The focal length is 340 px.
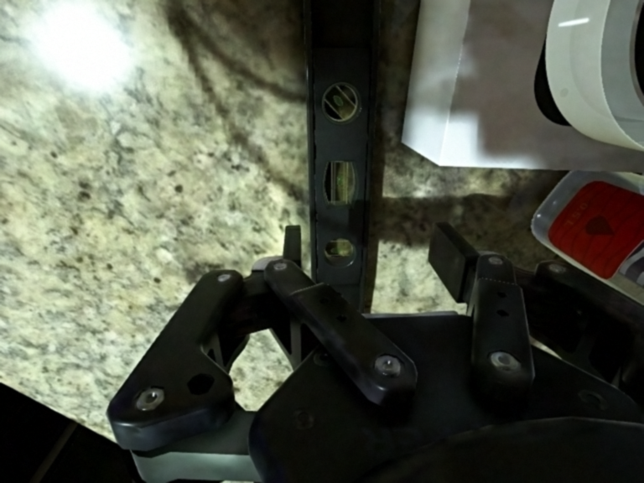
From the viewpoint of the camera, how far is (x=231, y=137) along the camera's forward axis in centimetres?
21.2

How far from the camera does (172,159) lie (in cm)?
21.6

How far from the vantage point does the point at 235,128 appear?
210mm

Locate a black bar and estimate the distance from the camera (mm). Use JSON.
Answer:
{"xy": [328, 64], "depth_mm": 184}

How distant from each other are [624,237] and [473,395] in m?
0.161

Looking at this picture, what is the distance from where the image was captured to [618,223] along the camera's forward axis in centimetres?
18.1

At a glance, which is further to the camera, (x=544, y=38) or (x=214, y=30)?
(x=214, y=30)

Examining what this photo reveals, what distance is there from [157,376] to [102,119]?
0.189m

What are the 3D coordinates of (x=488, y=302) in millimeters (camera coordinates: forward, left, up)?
(94, -45, -17)

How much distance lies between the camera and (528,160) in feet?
0.513

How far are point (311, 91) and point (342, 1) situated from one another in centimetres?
4.6

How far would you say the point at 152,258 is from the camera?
9.66 inches

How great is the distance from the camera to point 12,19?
18.2cm

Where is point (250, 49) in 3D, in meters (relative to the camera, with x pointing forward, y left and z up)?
(0.192, 0.040, 0.107)

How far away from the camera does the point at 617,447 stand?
37 mm

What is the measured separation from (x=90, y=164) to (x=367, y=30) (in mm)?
184

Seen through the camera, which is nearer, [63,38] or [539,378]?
[539,378]

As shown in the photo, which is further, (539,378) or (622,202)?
(622,202)
